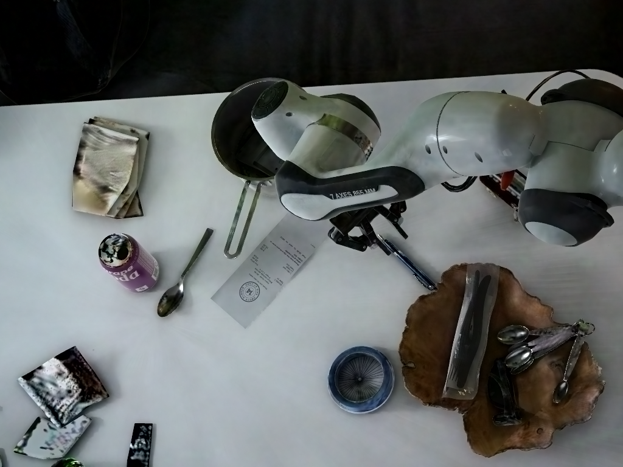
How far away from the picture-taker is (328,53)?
3.319 metres

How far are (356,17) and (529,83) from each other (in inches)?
18.28

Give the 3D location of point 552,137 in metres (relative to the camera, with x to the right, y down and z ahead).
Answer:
(0.300, -0.120, 2.379)

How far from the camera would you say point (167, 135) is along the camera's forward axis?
10.184 feet

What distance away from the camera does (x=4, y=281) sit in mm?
3091

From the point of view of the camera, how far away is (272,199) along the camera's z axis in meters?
3.018

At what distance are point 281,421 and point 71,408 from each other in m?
0.340

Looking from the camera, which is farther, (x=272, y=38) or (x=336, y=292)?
(x=272, y=38)

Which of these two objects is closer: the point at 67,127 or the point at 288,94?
the point at 288,94

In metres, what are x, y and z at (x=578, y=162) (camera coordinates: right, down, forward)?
(0.329, -0.087, 2.352)

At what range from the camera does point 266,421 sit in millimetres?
2898

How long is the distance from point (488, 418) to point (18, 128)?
0.957 metres

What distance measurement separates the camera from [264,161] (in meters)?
2.959

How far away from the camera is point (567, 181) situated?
2347mm

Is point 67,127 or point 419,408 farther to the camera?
point 67,127

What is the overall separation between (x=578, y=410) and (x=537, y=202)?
0.492 m

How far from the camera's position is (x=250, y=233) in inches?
118.43
